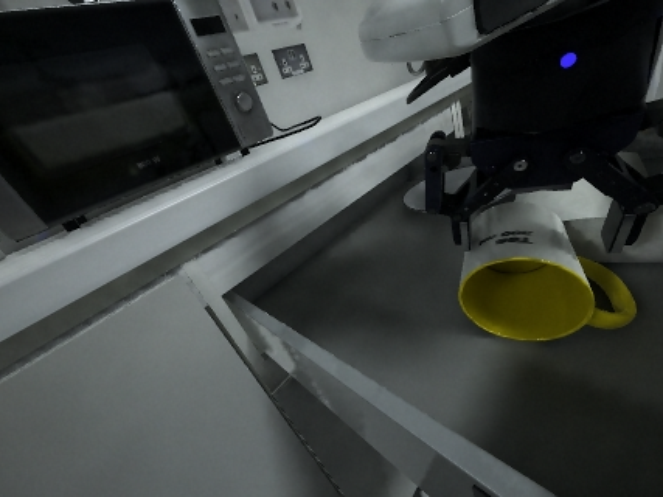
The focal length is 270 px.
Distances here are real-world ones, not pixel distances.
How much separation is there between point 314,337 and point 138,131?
0.414 meters

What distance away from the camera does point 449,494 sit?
142mm

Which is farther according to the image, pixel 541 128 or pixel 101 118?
pixel 101 118

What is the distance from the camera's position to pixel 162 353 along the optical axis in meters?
0.231

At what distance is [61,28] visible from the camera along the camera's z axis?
0.341 m

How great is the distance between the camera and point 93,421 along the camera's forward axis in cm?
20.5

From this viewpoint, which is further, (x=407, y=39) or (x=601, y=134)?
(x=601, y=134)

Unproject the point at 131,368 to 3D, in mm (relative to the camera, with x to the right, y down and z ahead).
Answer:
(-167, 100, 217)

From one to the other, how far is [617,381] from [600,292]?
0.087 m

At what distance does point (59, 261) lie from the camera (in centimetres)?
18.1

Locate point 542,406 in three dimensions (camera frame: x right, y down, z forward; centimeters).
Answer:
(13.8, 10.3, 17.9)

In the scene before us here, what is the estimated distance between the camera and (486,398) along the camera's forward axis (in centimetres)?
19.3

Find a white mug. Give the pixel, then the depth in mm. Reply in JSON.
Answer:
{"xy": [520, 266], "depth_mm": 274}

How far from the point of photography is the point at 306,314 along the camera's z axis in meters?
0.348

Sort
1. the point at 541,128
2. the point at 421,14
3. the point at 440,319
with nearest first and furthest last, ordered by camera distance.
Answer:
1. the point at 421,14
2. the point at 541,128
3. the point at 440,319

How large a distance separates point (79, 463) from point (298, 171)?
316mm

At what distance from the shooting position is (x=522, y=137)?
15.9cm

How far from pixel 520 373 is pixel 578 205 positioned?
18.6 cm
